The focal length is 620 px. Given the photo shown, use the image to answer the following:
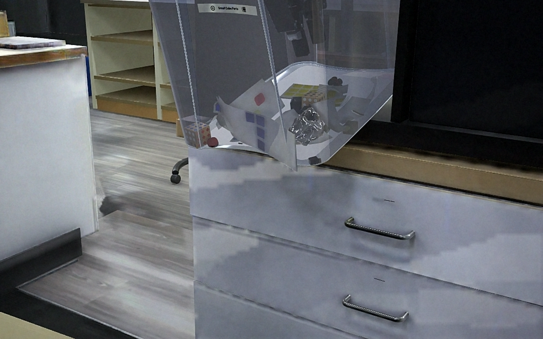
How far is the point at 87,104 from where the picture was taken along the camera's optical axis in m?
2.47

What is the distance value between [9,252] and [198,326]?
4.281 ft

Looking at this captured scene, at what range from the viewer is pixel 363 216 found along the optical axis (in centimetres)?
97.5

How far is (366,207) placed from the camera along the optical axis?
3.174ft

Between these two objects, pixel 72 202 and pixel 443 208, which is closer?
pixel 443 208

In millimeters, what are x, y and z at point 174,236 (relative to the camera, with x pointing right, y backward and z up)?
(-432, -2748, -298)

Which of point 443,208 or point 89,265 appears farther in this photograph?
point 89,265

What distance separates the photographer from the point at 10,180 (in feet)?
7.28

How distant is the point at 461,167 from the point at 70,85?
1860mm

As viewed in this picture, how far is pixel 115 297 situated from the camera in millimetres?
2237

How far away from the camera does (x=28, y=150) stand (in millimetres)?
2265

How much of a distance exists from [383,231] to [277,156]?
0.21 meters

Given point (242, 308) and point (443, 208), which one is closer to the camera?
point (443, 208)

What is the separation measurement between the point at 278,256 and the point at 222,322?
217 millimetres

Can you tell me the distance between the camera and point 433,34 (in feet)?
2.92

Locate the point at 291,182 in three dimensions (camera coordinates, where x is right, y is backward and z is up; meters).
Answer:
(0.033, -1.031, -0.022)

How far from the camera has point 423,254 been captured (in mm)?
936

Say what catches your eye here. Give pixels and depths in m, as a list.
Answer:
- whitish packet (287, 155): 0.834 m
- counter drawer (412, 230): 0.936 m
- flat grey slab (42, 42): 2.327 m
